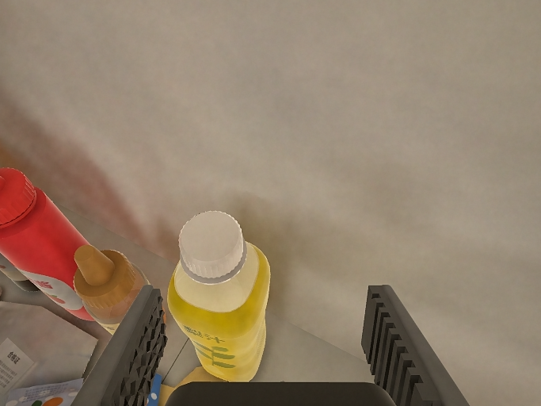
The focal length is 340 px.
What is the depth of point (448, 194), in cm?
13.8
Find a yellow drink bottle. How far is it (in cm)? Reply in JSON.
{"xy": [219, 306], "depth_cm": 17.4}
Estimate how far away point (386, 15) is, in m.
0.10
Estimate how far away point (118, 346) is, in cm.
8.4
